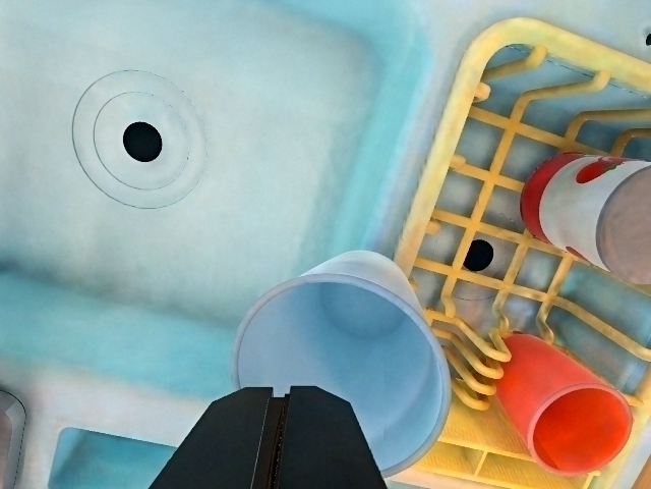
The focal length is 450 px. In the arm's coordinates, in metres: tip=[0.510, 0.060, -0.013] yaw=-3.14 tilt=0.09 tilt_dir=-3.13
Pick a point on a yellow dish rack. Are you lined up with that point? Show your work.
Yellow dish rack: at (480, 457)
Spot straight below the gripper: (287, 322)
Gap right in the image: about 0.082 m
Gap up in the image: about -0.081 m
Image right, in the arm's axes = (cos(yaw), sin(yaw)) = (cos(-3.14), sin(-3.14)) = (-1.000, -0.002)
Image up, in the arm's axes = (-sin(yaw), cos(yaw)) = (0.002, -1.000)
Move = gap right * image right + gap up * image up = 0.082 * (-1.000, -0.002) + (-0.081) * (0.002, -1.000) = (-0.082, 0.081) m
Goal = tip + move = (0.510, 0.060) + (-0.082, 0.081) = (0.428, 0.141) m
Distance to move = sqrt((-0.082)^2 + 0.081^2) = 0.115 m
Lined up (within 0.02 m)? 0.115 >= 0.02, so no
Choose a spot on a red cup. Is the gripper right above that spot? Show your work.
Red cup: at (561, 401)
Spot straight below the gripper: (287, 322)
Gap right in the image: about 0.130 m
Gap up in the image: about -0.069 m
Image right, in the arm's axes = (cos(yaw), sin(yaw)) = (cos(-3.14), sin(-3.14)) = (-1.000, -0.002)
Image up, in the arm's axes = (-sin(yaw), cos(yaw)) = (0.002, -1.000)
Move = gap right * image right + gap up * image up = 0.130 * (-1.000, -0.002) + (-0.069) * (0.002, -1.000) = (-0.130, 0.069) m
Goal = tip + move = (0.510, 0.060) + (-0.130, 0.069) = (0.380, 0.129) m
Distance to move = sqrt((-0.130)^2 + 0.069^2) = 0.147 m
Lined up (within 0.02 m)? 0.147 >= 0.02, so no
